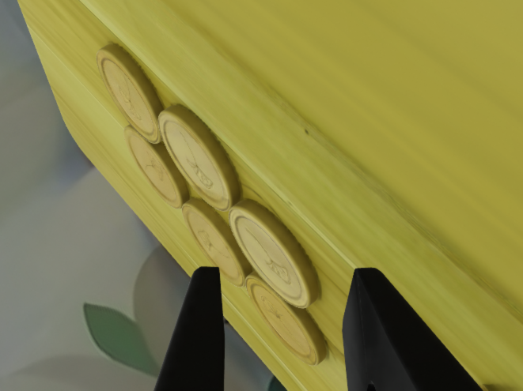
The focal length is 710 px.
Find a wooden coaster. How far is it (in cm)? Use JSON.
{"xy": [308, 338], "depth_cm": 47.8}
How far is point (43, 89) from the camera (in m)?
0.832
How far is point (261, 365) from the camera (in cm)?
68.6
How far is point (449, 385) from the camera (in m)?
0.072
